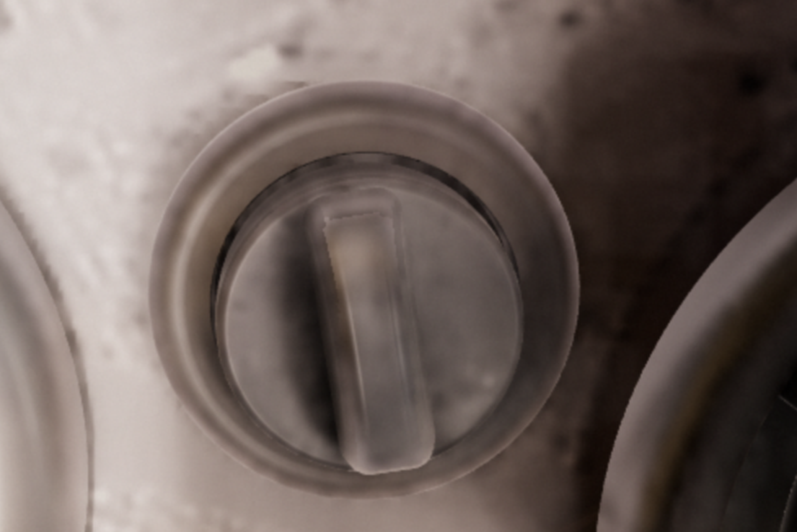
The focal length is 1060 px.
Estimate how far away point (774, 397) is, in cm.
12.5
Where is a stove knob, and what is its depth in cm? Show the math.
Pixel: (377, 379)
Endpoints: (257, 208), (477, 428)
Apparent size = √((477 - 257)² + (428 - 208)²) = 311 px
Real size ≈ 3.7 cm
Depth = focal length × real size / apparent size = 1060 × 3.7 / 311 = 12.6 cm
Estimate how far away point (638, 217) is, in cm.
13.4
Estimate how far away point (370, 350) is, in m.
0.114
